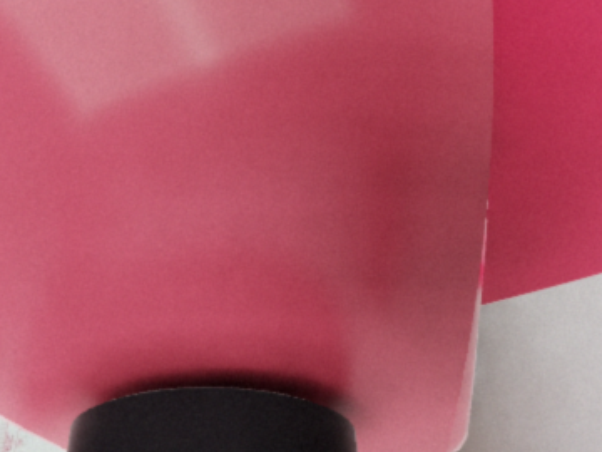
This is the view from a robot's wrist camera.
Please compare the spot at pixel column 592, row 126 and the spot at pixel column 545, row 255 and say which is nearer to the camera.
the spot at pixel column 592, row 126
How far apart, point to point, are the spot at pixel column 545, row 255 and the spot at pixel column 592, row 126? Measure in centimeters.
3.2 centimetres
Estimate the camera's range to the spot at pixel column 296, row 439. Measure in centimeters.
9.4 centimetres
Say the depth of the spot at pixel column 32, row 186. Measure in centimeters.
6.4 centimetres
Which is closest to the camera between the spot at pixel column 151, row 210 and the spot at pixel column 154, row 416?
the spot at pixel column 151, row 210
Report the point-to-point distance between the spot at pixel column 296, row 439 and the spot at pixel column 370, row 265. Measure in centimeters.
3.8 centimetres
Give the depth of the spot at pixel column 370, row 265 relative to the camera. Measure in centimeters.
8.3 centimetres
